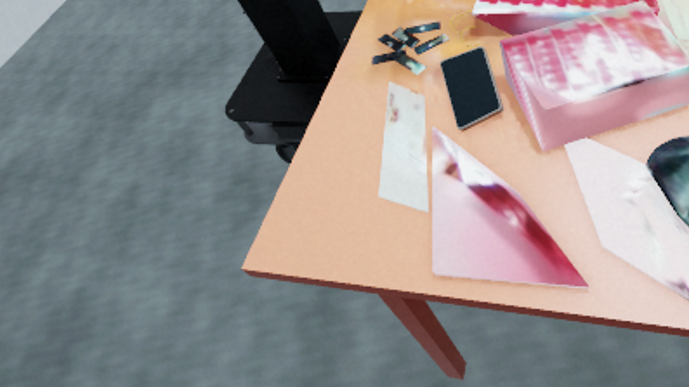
- Depth reading at the spot at <688, 200>?
- approx. 19.4 inches
- Say the depth of the white sheet @ <618, 210>.
- approx. 21.4 inches
- how far is the white sheet @ <618, 210> from the spot at <311, 82> in real life
- approx. 41.4 inches
- How far does the camera sit from the spot at <630, 203>?
- approx. 21.3 inches
- So how far away from us is the translucent sheet @ <688, 11> in this picture?
- approx. 25.8 inches
- What's the camera's distance to the spot at <630, 28>?
- approx. 23.9 inches
